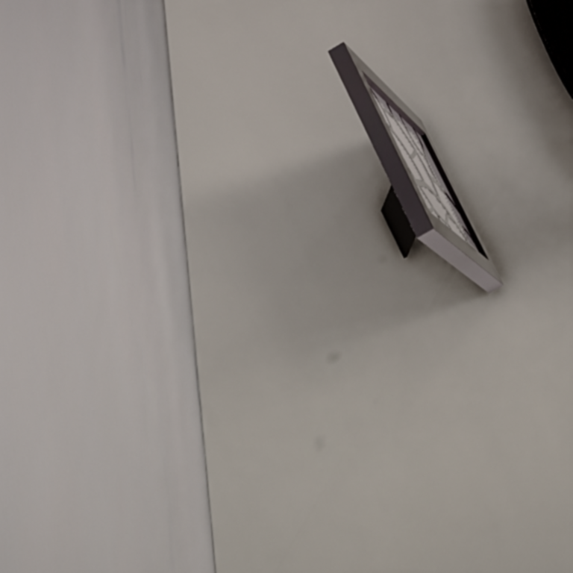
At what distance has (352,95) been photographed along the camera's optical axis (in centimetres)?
101.6

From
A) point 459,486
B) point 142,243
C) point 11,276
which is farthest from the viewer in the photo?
point 459,486

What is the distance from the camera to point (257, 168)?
1.168 m

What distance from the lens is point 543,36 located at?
113.9 cm

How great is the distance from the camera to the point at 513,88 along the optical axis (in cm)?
117.6

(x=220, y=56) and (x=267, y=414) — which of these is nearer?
(x=267, y=414)

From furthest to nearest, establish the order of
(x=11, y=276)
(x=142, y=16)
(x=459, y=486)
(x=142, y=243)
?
(x=459, y=486) > (x=142, y=16) > (x=142, y=243) > (x=11, y=276)

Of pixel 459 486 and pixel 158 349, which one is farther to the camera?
pixel 459 486

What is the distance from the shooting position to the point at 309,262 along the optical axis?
1.147 meters

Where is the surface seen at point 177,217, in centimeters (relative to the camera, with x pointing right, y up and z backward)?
(-6.3, 4.0, -112.1)

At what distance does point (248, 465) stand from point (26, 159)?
59.3cm

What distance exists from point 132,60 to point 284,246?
0.250 m

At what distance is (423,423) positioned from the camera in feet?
3.651

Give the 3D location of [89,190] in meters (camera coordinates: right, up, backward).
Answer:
(-0.069, 0.034, -0.683)

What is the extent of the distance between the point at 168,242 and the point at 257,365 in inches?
5.09

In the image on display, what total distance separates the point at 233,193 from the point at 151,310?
295 mm

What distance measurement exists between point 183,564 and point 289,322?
26.8 cm

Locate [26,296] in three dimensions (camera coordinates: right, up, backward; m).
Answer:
(-0.068, -0.003, -0.507)

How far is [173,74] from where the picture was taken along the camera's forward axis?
1.191 m

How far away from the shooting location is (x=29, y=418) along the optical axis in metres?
0.489

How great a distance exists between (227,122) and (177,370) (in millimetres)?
240

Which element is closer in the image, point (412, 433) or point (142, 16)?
point (142, 16)

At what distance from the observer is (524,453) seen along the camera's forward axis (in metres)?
1.104
